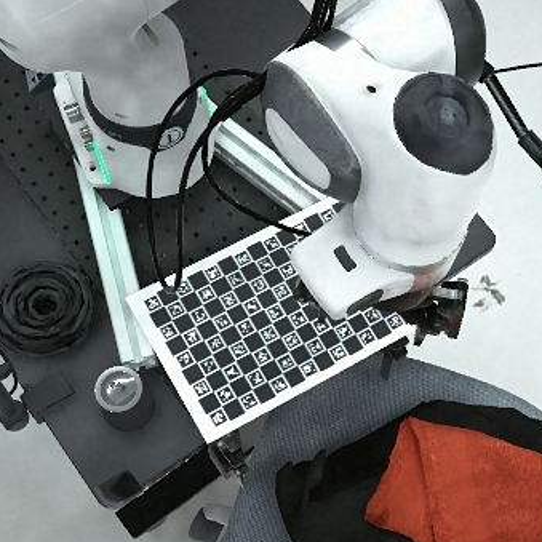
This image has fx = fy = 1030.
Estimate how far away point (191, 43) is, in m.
1.410
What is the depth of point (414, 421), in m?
1.282
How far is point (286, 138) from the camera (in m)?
0.714
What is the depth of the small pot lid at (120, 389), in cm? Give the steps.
True span ≈ 5.3 cm
Opposite edges: (94, 389), (142, 389)
Span in the image = 142 - 94 = 48 px
Depth = focal length × true span / span in the image = 1030 × 5.3 / 48 = 113.7 cm
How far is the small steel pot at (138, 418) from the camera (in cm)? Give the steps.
True span ≈ 5.9 cm
Opposite edges: (108, 424), (154, 399)
Span in the image = √((154 - 108)² + (424 - 399)²) = 52 px
Depth = focal length × true span / span in the image = 1030 × 5.9 / 52 = 116.9 cm
